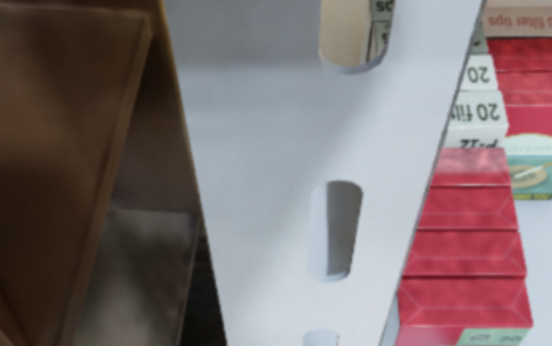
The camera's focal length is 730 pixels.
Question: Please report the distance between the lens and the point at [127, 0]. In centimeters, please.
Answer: Around 58.9 cm

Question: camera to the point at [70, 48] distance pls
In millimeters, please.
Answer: Around 577 mm

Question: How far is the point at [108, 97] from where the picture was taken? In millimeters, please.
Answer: Around 546 mm

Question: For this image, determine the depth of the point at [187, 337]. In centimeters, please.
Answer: Around 114.4 cm

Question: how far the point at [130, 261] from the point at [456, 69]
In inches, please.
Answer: Around 29.7 in

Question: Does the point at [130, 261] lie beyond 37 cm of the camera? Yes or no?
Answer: Yes

